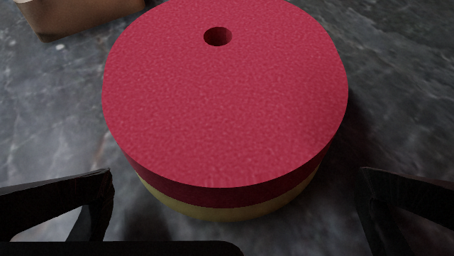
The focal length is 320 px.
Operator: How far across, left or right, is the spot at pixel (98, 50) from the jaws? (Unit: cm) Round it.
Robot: 8cm to the left.
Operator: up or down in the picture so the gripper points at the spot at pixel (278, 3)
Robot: Up.
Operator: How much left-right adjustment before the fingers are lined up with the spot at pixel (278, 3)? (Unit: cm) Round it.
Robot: 2cm to the right.
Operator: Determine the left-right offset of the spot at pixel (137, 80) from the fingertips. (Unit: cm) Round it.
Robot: 4cm to the left.
